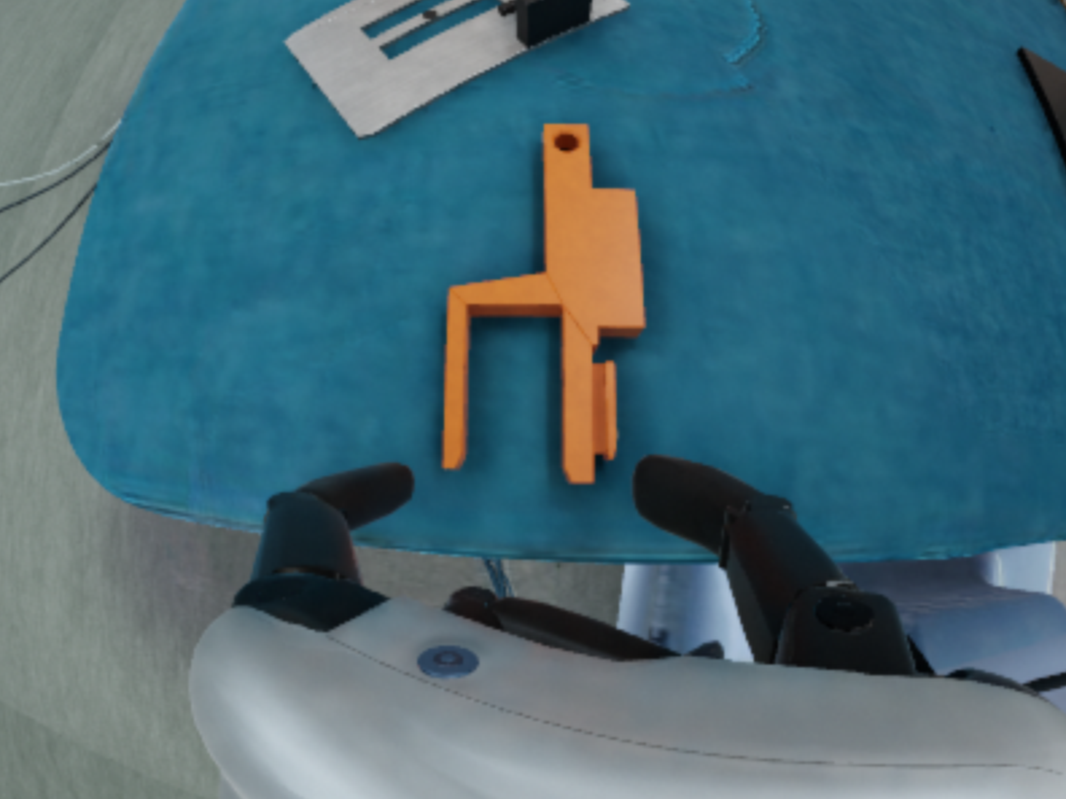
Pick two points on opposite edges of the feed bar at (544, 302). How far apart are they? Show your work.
Physical size ~ 6.1 cm
Opposite edges: (449, 299), (643, 306)
Size in the image = sqrt((643 - 449)**2 + (306 - 299)**2) = 194 px
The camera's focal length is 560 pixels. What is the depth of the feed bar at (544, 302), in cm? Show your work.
Depth = focal length * physical size / size in the image = 560 * 6.1 / 194 = 17.6 cm
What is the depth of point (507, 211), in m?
0.191
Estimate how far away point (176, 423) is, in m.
0.182
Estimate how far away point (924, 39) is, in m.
0.207
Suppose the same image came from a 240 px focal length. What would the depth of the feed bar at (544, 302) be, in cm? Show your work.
Depth = focal length * physical size / size in the image = 240 * 6.1 / 194 = 7.5 cm
